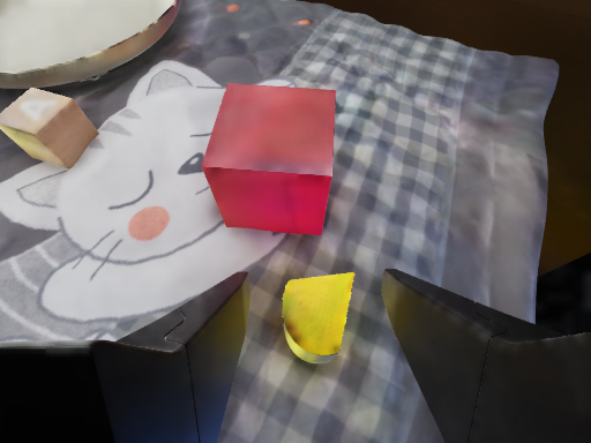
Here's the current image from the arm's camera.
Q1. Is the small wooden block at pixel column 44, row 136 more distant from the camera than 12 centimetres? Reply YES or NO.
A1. YES

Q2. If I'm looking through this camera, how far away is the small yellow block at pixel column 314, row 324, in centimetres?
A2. About 10.5 centimetres

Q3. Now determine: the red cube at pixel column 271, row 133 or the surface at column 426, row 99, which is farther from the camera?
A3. The surface at column 426, row 99

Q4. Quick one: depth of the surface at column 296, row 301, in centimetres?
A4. About 10.9 centimetres

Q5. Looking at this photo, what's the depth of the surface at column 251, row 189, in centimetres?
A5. About 12.5 centimetres

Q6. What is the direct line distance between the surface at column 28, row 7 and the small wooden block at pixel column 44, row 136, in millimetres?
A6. About 203 millimetres

